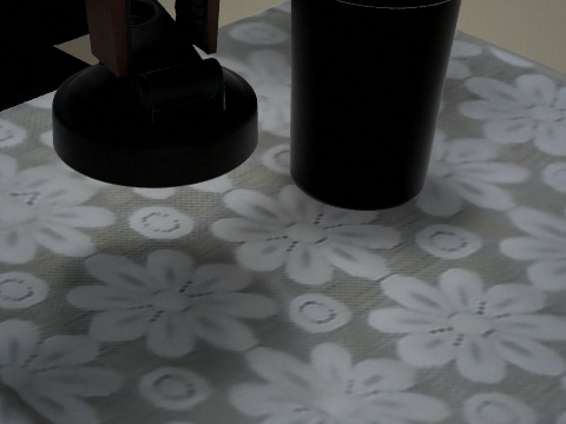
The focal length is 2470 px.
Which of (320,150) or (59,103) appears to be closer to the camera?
(59,103)

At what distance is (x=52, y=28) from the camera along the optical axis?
2.469 m

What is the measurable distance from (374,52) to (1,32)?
1336 millimetres

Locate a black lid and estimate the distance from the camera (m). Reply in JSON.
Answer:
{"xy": [192, 126], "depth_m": 1.056}

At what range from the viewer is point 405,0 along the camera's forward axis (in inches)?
44.40

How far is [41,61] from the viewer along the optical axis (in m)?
2.564

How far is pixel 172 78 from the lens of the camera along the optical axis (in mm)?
1051

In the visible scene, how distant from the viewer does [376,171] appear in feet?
3.861

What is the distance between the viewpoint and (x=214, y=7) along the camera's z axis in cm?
106.4

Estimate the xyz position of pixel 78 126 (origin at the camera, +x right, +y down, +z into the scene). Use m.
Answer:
(-0.088, -0.037, 1.061)

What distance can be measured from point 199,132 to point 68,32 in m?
1.452

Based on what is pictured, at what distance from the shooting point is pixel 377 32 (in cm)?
113.5

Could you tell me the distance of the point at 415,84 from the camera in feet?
3.797

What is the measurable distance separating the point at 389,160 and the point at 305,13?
8.3 centimetres

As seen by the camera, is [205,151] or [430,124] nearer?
[205,151]

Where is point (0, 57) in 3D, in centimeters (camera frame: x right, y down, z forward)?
(-28.1, -15.4, 245.3)

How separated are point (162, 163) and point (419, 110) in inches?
6.59
